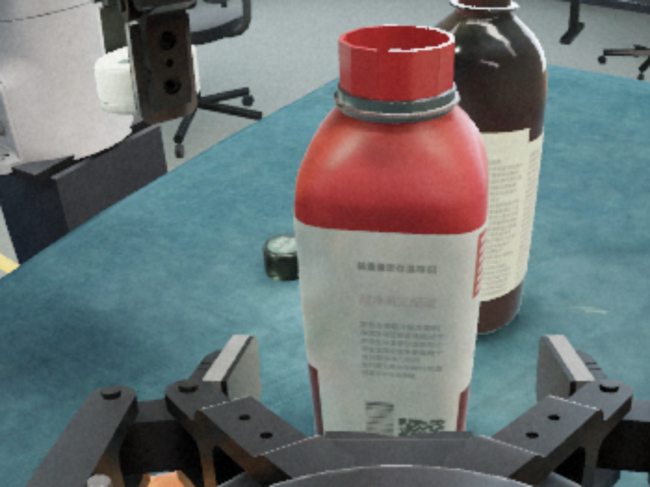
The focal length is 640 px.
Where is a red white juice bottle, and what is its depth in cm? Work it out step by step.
Position in the image: (368, 162)
Opposite edges: (295, 230), (486, 230)
Size in the image = 486 - 295 = 191 px
True size ~ 5.7 cm
Depth = focal length * true size / size in the image = 640 * 5.7 / 191 = 19.1 cm
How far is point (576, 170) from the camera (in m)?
0.54
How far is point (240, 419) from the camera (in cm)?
12.3
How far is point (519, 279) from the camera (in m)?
0.34
